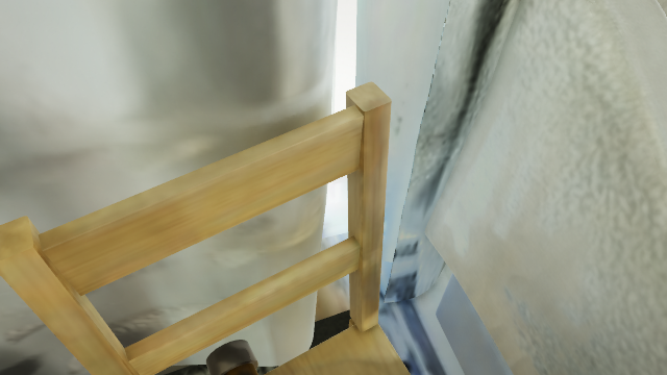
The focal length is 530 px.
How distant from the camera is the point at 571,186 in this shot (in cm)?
50.1

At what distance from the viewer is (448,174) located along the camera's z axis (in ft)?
2.321

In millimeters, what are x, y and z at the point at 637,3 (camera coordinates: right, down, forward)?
(260, -157, 451)

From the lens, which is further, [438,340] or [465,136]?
[438,340]

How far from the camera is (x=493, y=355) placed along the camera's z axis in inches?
30.10

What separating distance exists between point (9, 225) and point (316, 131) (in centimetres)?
21.0

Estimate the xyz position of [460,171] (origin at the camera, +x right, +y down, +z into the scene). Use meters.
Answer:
(0.165, -0.021, 0.686)

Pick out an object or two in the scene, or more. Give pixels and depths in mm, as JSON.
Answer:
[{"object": "wooden chair", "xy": [307, 159], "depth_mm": 402}]

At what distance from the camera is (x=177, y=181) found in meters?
0.359

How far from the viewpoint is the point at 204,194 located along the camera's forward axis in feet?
1.208

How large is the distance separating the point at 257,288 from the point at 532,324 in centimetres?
33.3

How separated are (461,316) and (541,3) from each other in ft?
1.694

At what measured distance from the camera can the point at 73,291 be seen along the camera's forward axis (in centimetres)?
37.4

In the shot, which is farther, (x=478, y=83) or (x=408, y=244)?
(x=408, y=244)

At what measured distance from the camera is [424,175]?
0.697 m

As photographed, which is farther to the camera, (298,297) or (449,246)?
(449,246)

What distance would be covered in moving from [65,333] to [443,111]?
43.3 centimetres

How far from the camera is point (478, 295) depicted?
72.2 cm
